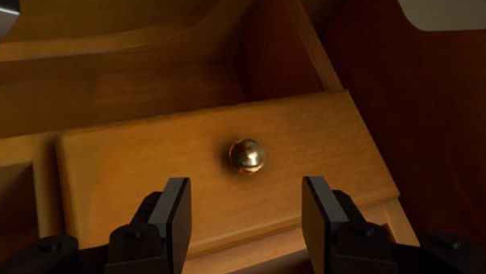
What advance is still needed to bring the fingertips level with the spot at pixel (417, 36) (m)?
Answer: 0.251 m
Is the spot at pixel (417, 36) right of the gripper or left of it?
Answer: right
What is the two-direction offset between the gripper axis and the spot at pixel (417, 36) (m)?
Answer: 0.158 m right, 0.049 m up
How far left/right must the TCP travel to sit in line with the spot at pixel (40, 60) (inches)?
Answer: 7.3 in left
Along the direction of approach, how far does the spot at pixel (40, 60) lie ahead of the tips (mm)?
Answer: 253 mm
